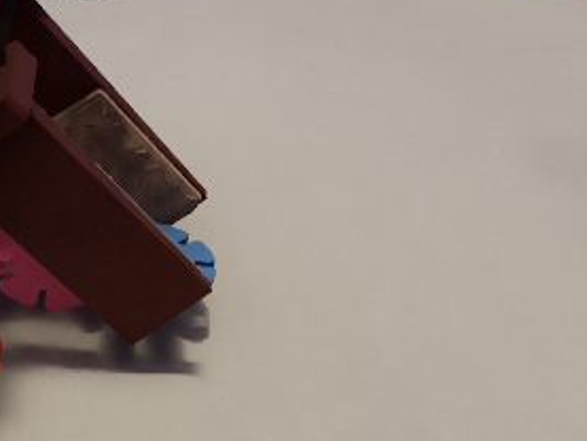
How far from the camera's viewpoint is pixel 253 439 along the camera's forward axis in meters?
0.344

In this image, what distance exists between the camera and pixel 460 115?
0.501 m

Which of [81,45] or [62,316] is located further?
[81,45]

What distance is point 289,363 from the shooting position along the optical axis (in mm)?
370

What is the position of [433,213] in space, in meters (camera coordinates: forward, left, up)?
(0.443, -0.040, 0.002)

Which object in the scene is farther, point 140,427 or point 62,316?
point 62,316

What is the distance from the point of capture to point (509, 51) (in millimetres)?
552

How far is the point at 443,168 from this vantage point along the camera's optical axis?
467 millimetres

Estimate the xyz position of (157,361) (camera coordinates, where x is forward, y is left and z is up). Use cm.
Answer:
(36.2, 3.2, -3.3)

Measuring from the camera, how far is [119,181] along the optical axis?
1.228 feet

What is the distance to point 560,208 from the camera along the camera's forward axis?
0.458 meters

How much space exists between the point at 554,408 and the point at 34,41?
0.151 metres

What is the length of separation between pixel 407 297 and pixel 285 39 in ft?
0.503

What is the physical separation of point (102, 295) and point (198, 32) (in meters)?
0.193

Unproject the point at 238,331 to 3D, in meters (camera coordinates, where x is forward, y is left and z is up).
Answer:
(0.377, 0.013, -0.027)

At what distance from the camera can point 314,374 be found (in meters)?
0.368

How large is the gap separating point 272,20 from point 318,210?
127mm

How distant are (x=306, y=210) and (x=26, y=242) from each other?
116mm

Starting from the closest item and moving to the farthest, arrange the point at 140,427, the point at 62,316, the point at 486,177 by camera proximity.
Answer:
the point at 140,427 < the point at 62,316 < the point at 486,177

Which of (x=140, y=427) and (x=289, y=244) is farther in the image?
(x=289, y=244)

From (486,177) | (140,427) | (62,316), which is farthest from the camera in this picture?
(486,177)

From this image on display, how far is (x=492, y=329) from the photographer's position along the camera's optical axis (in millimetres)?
397

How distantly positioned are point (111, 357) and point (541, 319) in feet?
0.382
